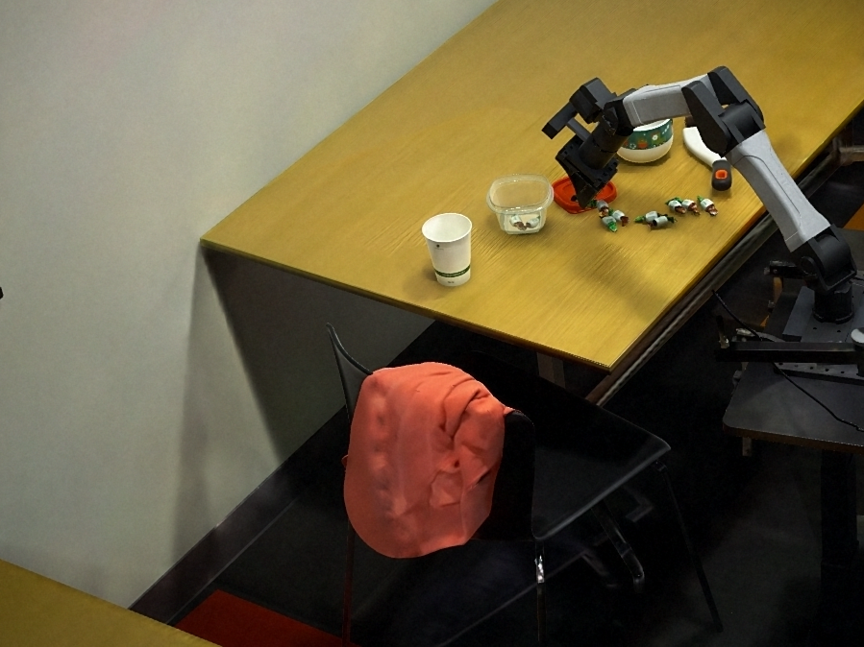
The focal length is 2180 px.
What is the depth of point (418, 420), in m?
3.502
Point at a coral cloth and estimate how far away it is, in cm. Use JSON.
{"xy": [406, 422], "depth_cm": 351.1}
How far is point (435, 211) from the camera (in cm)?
410.9
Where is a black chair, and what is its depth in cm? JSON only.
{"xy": [537, 490], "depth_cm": 383.5}
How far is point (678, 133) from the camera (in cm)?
424.9
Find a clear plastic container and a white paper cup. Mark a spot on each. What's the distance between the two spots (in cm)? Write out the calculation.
Clear plastic container: at (517, 194), depth ≈ 405.9 cm
White paper cup: at (452, 249), depth ≈ 384.1 cm
Gap across the image ≈ 15.9 cm
Depth gap = 405.9 − 384.1 = 21.8 cm
Distance = √(gap across the image² + depth gap²) = √(15.9² + 21.8²) = 27.0 cm
